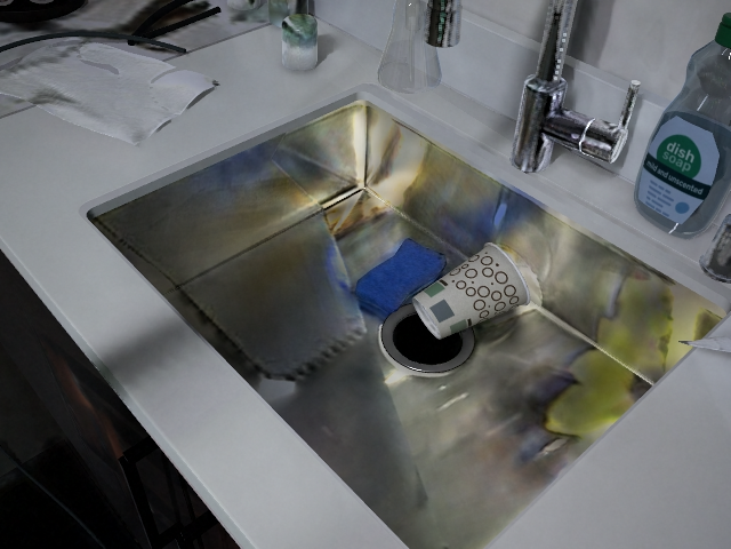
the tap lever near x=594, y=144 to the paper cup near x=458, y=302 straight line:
10 in
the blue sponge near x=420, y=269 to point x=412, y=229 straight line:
4 in
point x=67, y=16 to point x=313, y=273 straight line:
23 in
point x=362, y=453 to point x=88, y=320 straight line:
13 in
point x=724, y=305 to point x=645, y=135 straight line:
8 in
